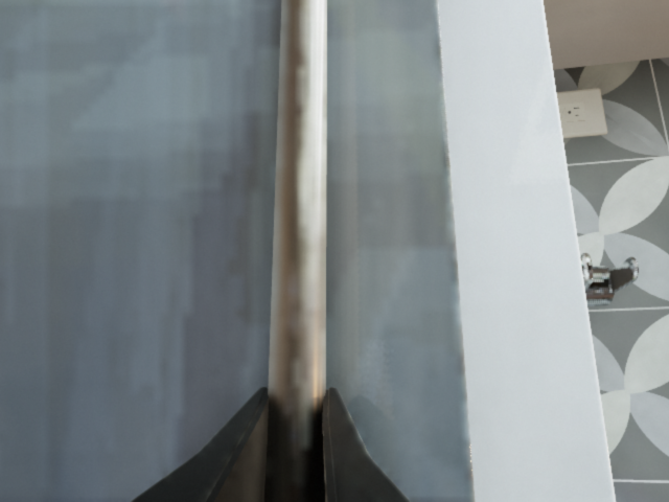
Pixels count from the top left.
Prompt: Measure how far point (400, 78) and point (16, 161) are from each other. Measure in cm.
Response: Approximately 13.1 cm

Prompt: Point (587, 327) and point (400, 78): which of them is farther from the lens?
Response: Point (587, 327)

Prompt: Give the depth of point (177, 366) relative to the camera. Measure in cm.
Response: Approximately 14.7 cm

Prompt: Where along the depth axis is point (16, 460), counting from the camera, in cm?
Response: Approximately 14.7 cm

